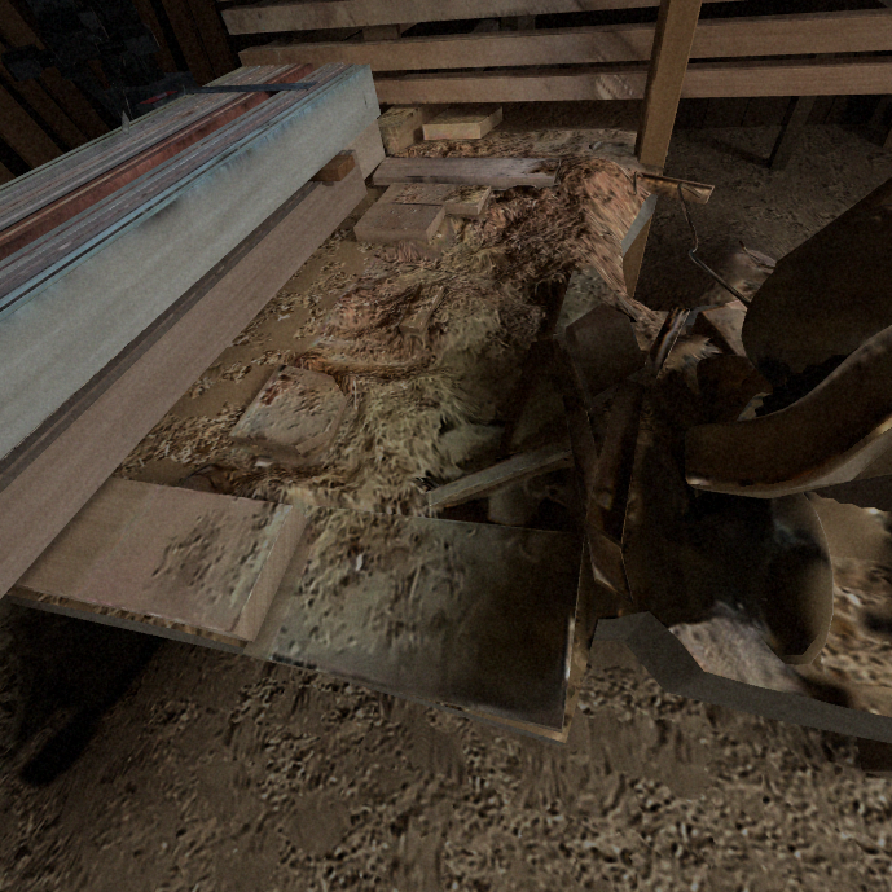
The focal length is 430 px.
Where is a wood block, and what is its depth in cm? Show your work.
Position in the image: (193, 579)
Opposite edges: (145, 614), (175, 487)
Size in the image = √((175 - 145)² + (614 - 487)²) = 130 px
Actual size ≈ 13.4 cm
Distance = focal length · actual size / size in the image = 430 · 13.4 / 130 = 44.3 cm
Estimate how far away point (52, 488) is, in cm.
44.1
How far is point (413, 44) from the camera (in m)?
0.999
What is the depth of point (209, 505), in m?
0.458
